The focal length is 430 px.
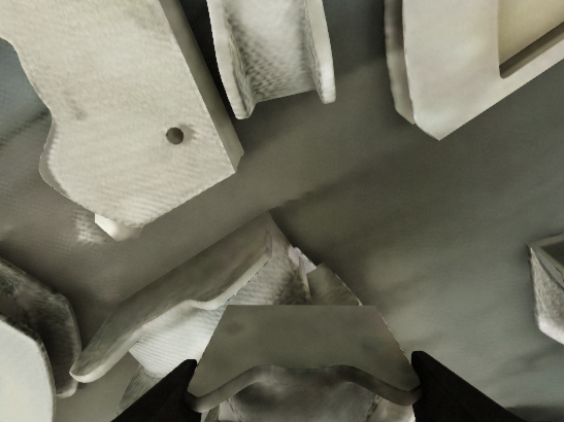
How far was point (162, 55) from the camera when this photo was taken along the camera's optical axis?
137mm

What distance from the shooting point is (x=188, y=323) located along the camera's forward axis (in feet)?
0.529

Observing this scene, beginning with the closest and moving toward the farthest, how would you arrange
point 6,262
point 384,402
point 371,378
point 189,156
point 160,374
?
1. point 371,378
2. point 384,402
3. point 189,156
4. point 160,374
5. point 6,262

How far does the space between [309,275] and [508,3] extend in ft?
0.421

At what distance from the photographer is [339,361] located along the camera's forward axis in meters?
0.106

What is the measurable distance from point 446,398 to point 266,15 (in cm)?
10.7

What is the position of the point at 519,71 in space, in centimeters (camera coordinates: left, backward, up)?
(-7.4, -13.4, 4.4)

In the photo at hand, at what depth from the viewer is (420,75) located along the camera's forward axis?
135mm

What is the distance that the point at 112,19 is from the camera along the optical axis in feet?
0.438

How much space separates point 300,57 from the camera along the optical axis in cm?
13.4

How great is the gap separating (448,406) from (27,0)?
158mm

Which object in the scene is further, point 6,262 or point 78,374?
point 6,262

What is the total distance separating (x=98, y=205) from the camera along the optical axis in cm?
15.6

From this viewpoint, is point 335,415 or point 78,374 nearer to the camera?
point 335,415

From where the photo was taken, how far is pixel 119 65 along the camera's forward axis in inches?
5.46

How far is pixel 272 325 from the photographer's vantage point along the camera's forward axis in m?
0.120

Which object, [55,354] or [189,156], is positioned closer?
[189,156]

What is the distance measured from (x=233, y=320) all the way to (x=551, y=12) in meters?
0.142

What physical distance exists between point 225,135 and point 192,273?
60mm

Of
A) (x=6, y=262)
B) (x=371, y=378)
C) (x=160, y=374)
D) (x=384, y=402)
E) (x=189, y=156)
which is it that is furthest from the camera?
(x=6, y=262)

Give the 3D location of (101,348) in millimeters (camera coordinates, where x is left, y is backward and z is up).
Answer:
(70, -169, -54)

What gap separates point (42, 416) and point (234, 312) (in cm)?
13.4

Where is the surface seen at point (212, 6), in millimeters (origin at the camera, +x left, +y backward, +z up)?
(19, -120, 57)
